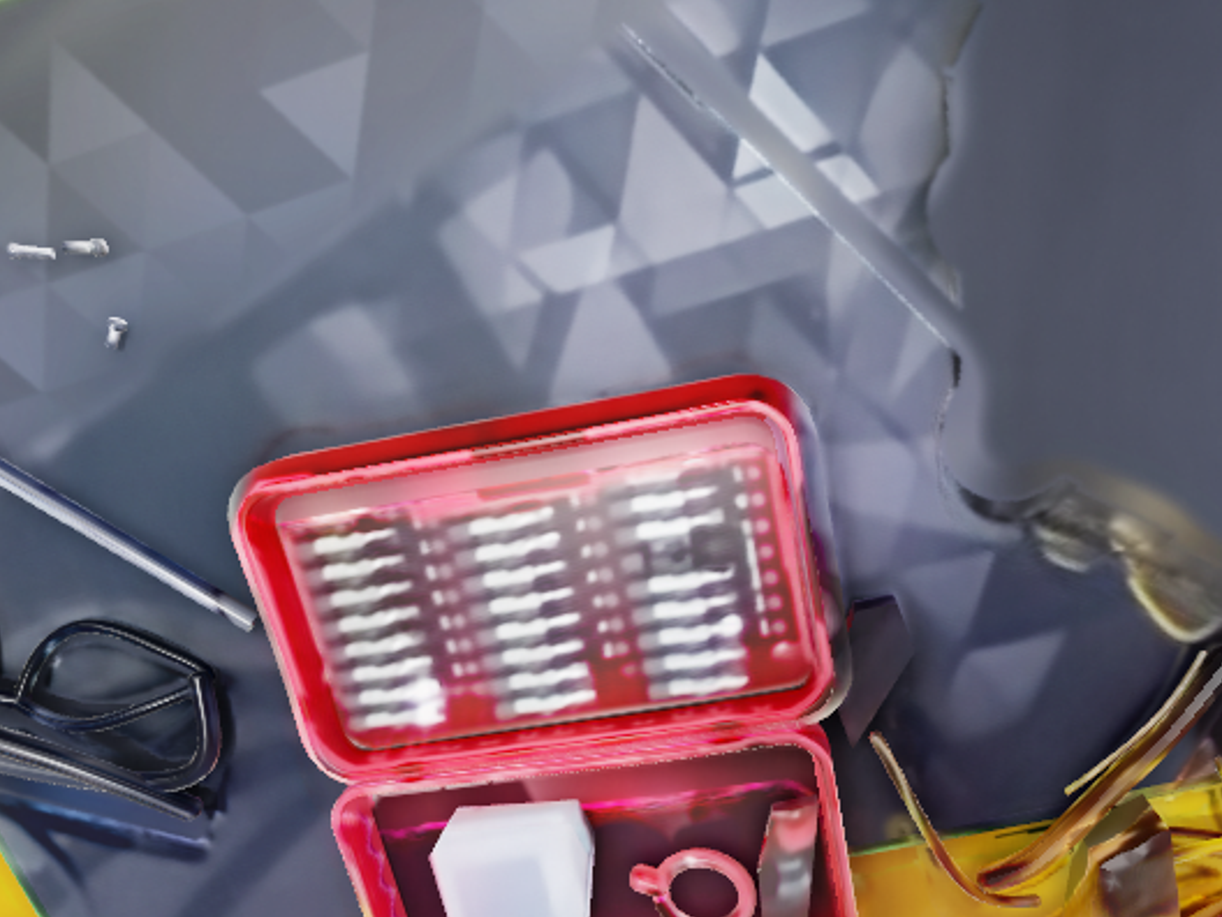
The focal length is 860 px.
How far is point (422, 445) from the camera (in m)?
0.245
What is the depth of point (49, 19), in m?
0.234
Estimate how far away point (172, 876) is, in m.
0.312
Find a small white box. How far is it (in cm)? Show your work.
Position in the image: (533, 874)
Endpoints: (437, 886), (592, 869)
Span in the image = sqrt((592 - 437)^2 + (886 - 869)^2) = 156 px
Real span: about 5.2 cm
Distance = focal length * real span / span in the image = 860 * 5.2 / 156 = 28.7 cm
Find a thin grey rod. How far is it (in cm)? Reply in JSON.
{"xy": [26, 492], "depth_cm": 26.8}
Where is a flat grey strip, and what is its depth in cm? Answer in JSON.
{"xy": [794, 837], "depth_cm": 28.0}
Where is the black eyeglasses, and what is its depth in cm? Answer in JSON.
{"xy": [70, 763], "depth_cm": 27.7}
